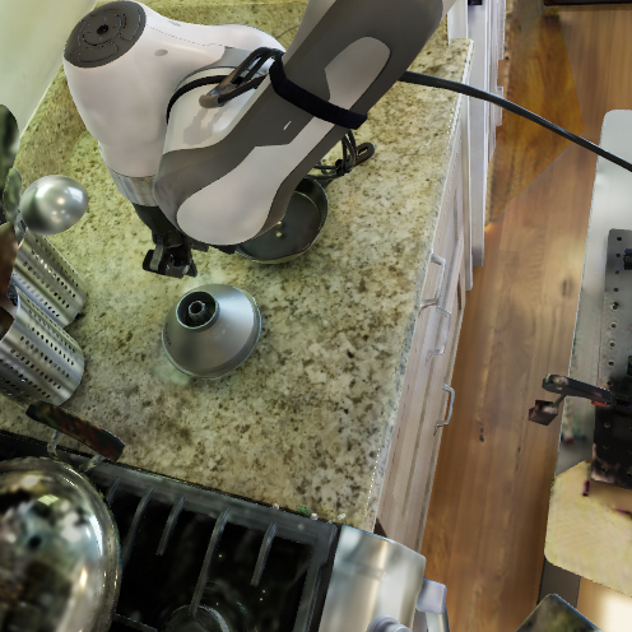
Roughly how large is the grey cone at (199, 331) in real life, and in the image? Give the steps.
True size ≈ 13.2 cm
Opposite edges: (162, 331), (261, 331)
Size in the image = 261 − 162 = 99 px
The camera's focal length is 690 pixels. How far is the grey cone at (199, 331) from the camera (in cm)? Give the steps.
Depth = focal length × true size / size in the image = 690 × 13.2 / 99 = 92.0 cm
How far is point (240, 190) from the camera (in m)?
0.48
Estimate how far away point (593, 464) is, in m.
0.77
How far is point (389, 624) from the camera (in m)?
0.69
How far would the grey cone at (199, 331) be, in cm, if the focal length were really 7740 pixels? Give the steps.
Depth = focal length × true size / size in the image = 7740 × 13.2 / 99 = 1032.0 cm
